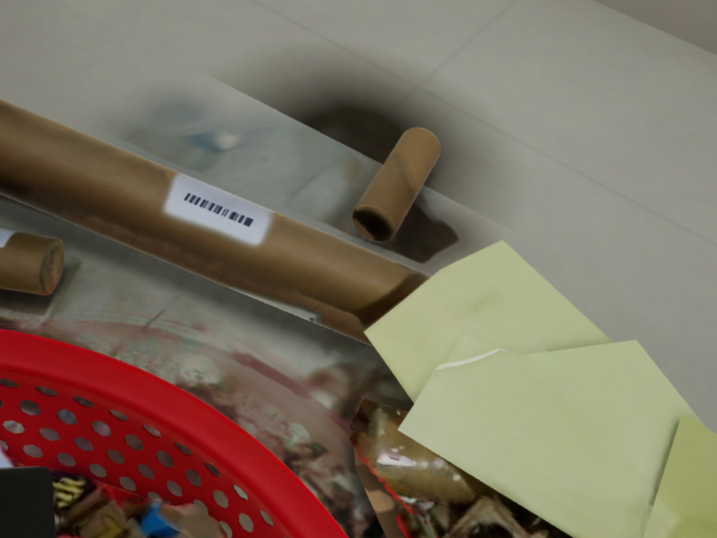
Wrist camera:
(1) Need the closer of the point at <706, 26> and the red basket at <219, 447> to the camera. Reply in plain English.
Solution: In this photo, of the point at <706, 26> and the red basket at <219, 447>, the one closer to the camera is the red basket at <219, 447>.
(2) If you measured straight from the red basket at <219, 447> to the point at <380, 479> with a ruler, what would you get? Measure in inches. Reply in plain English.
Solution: The distance from the red basket at <219, 447> to the point at <380, 479> is 7.2 inches.
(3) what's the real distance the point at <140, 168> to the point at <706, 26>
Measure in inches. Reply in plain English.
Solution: The point at <140, 168> and the point at <706, 26> are 39.3 inches apart.
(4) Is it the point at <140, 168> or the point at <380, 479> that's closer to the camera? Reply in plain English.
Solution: The nearer to the camera, of the point at <140, 168> and the point at <380, 479>, is the point at <380, 479>.
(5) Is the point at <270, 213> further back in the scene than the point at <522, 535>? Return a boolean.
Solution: True
